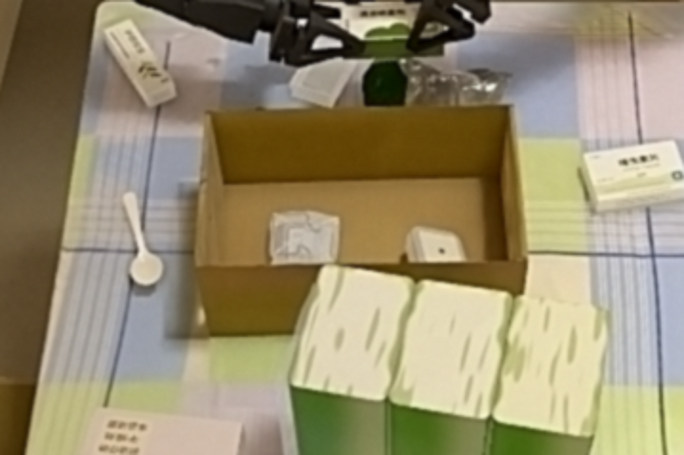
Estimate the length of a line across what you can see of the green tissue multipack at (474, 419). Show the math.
Physical size: about 27.1 cm
Opposite edges: (274, 382), (592, 441)
Size in pixels = sqrt((592 - 274)^2 + (441 - 382)^2) = 323 px
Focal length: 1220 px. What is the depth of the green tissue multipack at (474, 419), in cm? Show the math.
Distance from the camera = focal length * physical size / size in pixels = 1220 * 27.1 / 323 = 102.4 cm
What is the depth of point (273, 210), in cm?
140.4
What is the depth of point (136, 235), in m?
1.384
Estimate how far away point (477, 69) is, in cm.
146.7
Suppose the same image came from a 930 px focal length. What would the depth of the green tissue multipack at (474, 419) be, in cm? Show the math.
Distance from the camera = focal length * physical size / size in pixels = 930 * 27.1 / 323 = 78.0 cm
